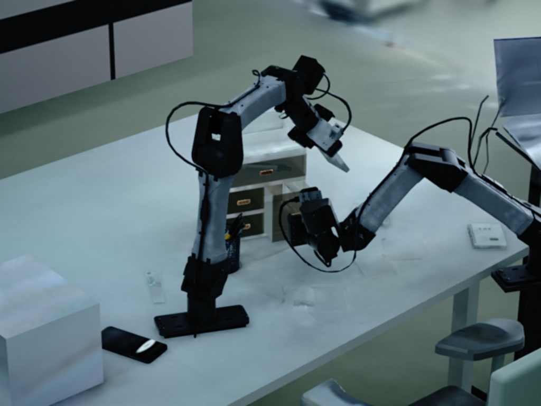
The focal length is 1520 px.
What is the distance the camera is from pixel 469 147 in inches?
132.88

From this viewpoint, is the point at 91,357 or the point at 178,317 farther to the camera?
the point at 178,317

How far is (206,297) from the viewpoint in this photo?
10.617 feet

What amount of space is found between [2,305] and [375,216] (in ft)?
2.871

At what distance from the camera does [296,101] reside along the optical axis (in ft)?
10.954

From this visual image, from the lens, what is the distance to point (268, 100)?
3.237 meters

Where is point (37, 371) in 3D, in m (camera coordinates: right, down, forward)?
(-0.455, 0.328, 2.975)

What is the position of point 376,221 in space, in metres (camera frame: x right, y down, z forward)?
(0.238, 0.041, 3.403)

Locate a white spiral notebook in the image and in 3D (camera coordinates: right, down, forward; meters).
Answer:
(493, 237), at (0.534, 0.083, 3.657)

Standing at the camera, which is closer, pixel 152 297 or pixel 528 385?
pixel 528 385

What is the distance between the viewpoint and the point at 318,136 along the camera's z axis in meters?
3.375

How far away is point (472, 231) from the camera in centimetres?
368.3

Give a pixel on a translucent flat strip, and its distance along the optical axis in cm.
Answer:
(157, 296), 341.0 cm

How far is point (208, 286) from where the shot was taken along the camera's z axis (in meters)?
3.235

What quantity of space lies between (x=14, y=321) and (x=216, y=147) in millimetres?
553

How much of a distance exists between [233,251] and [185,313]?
24.0 centimetres

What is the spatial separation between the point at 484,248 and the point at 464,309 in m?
0.333

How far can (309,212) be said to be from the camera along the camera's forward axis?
3.390 metres

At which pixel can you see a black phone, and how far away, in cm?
(110, 337), 324.0 cm

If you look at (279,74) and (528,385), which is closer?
(528,385)
